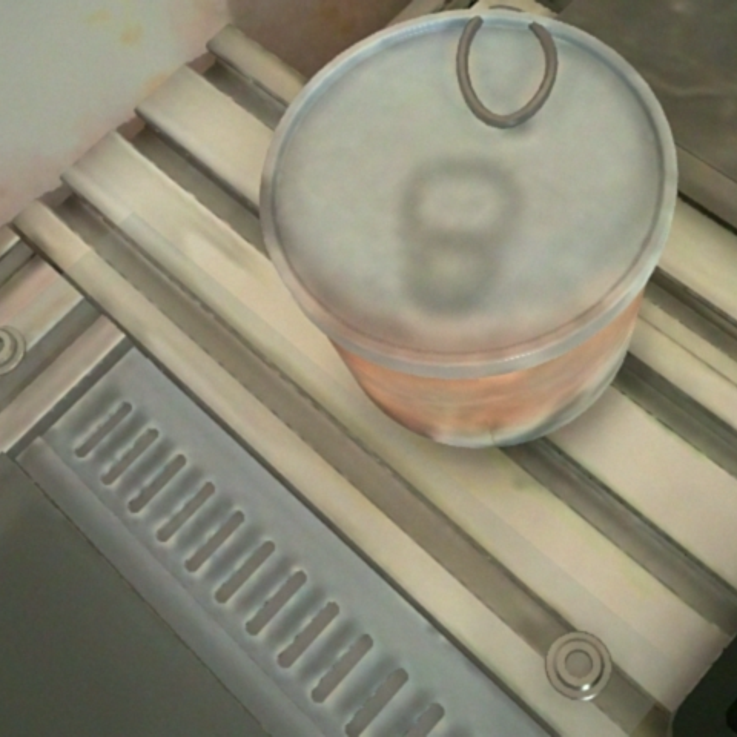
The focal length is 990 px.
A gripper closing on the can needs an opening of about 7.9cm.
